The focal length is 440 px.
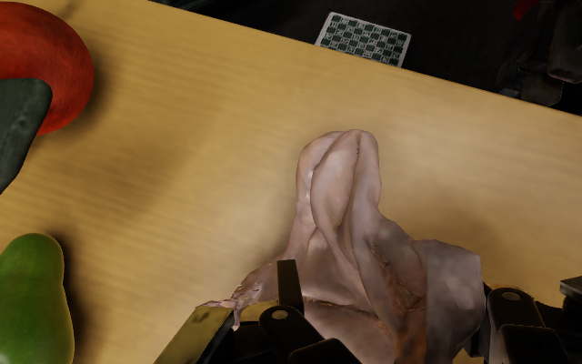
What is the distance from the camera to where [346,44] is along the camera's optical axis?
3.129 feet

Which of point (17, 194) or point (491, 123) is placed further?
point (17, 194)

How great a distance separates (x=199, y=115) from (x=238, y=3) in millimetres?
859

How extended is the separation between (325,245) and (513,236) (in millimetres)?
112

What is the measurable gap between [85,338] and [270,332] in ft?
0.67

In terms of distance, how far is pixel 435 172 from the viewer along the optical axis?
25.7 cm

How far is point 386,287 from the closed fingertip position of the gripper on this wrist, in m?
0.02

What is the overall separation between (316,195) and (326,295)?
47 millimetres

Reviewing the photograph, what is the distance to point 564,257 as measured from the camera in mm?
247

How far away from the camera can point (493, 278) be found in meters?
0.25

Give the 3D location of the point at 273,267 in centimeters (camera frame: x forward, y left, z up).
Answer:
(23.3, 0.9, -4.5)

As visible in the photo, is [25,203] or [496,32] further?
[496,32]

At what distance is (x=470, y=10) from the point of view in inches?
39.99

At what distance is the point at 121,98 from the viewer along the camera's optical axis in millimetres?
278

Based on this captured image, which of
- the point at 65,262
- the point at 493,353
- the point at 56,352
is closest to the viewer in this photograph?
the point at 493,353

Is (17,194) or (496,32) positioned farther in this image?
(496,32)

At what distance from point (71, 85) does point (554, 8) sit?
262mm

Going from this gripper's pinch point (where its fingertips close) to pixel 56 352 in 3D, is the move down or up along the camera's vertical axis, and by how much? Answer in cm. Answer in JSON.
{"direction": "down", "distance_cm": 5.2}

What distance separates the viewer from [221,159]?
0.884ft

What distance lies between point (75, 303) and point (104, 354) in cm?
3.6

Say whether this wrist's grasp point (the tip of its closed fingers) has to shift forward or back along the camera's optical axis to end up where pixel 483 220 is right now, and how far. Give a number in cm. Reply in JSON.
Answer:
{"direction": "forward", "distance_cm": 8.1}

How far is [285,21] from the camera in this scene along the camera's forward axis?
1.05 m

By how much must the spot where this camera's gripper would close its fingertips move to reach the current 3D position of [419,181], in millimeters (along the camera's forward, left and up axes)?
(86, -48, 36)

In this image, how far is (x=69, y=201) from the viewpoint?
0.28 m

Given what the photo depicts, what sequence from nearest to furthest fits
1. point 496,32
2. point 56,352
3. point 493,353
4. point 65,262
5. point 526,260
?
point 493,353
point 56,352
point 526,260
point 65,262
point 496,32

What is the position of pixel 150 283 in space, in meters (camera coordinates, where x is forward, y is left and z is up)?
(0.267, 0.085, -0.061)

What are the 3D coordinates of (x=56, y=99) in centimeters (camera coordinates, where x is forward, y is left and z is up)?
(23.1, 12.3, 4.3)
